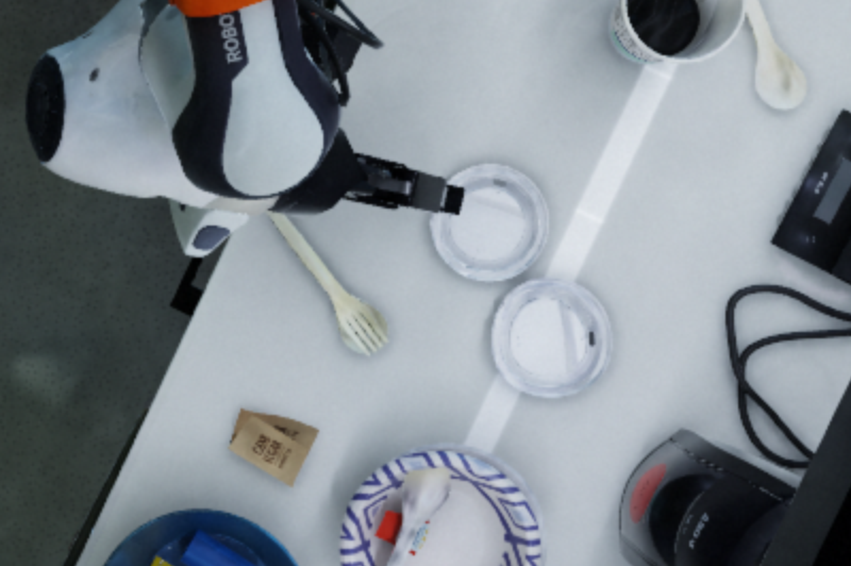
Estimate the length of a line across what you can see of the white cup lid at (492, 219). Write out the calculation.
True span ≈ 9.3 cm
Opposite edges: (466, 276), (516, 170)
Span in the image = √((516 - 466)² + (276 - 170)²) = 117 px
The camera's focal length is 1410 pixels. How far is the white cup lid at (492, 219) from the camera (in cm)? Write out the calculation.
Depth = focal length · true span / span in the image = 1410 · 9.3 / 117 = 112.1 cm
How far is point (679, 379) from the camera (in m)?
1.13
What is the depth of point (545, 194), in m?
1.13
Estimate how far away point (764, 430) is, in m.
1.12
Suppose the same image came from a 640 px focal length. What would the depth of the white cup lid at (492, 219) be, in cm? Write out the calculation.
Depth = focal length · true span / span in the image = 640 · 9.3 / 117 = 50.9 cm
